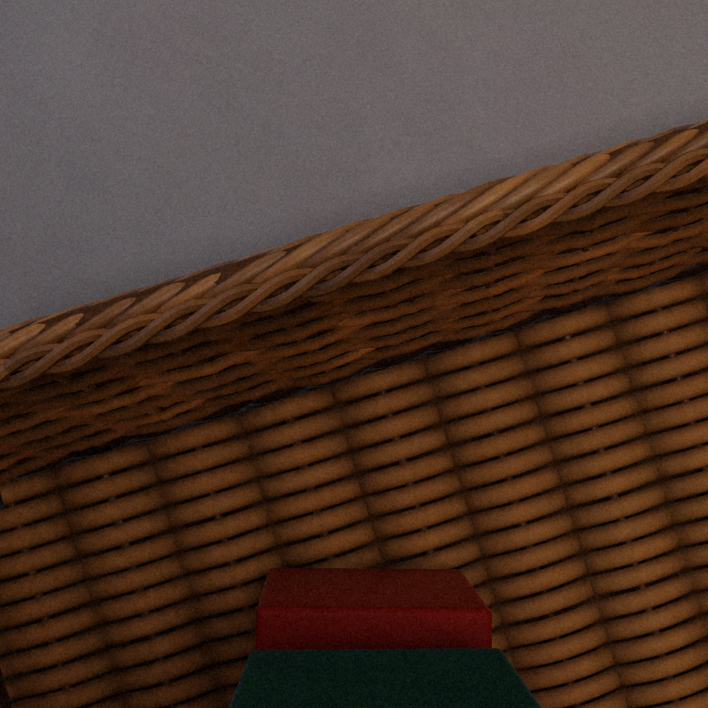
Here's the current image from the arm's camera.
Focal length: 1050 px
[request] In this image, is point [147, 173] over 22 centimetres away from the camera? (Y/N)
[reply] Y.
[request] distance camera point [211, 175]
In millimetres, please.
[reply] 280 millimetres.
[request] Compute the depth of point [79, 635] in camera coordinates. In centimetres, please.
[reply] 26.8 centimetres.
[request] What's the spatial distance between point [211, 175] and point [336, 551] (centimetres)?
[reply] 10.4 centimetres.
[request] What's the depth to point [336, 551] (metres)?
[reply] 0.268 metres.
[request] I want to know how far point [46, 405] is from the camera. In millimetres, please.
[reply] 241 millimetres.
